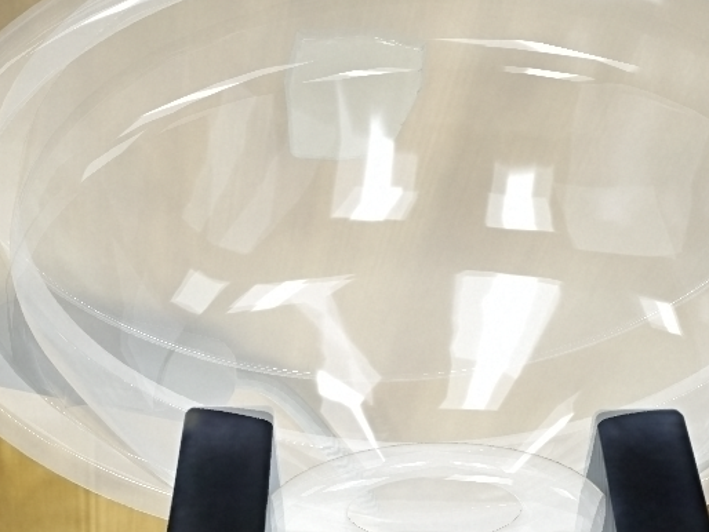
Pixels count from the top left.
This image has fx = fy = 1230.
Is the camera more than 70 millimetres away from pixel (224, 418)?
Yep.
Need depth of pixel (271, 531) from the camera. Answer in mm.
96 millimetres.
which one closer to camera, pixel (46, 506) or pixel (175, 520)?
Pixel (175, 520).
